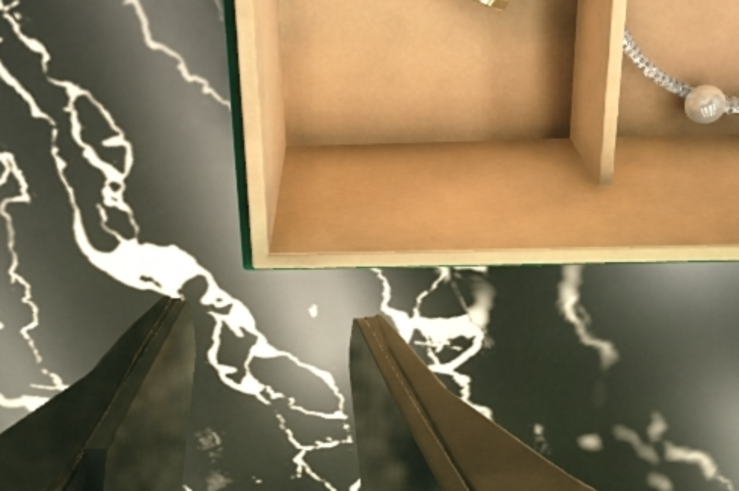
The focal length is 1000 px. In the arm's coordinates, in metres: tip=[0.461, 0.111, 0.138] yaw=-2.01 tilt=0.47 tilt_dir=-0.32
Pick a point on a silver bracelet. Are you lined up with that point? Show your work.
Silver bracelet: at (709, 107)
Where the gripper would land: (296, 100)
Offset right in the image ≈ 0.090 m
Offset up in the image ≈ 0.005 m
Image right, in the arm's axes = (cos(yaw), sin(yaw)) = (cos(-2.01), sin(-2.01)) = (-0.425, -0.905)
Image up, in the arm's axes = (-sin(yaw), cos(yaw)) = (0.905, -0.425)
Move = offset right × image right + offset up × image up = 0.090 × (-0.425, -0.905) + 0.005 × (0.905, -0.425) = (-0.034, -0.084) m
Goal = tip + move = (0.461, 0.111) + (-0.034, -0.084) = (0.427, 0.027) m
Distance to move = √((-0.034)² + (-0.084)²) = 0.091 m
Lined up (within 0.02 m)? 0.091 ≥ 0.02, so no
